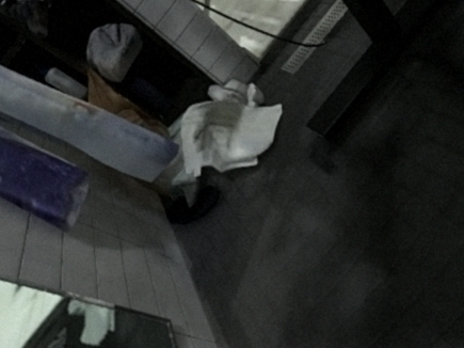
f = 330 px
is the grey cloth seen at (110,52) thinner than 0.34m across
True or false? Answer: True
camera to the grey cloth seen at (110,52) distance pls
Reply in plain English. Answer: About 0.979m.
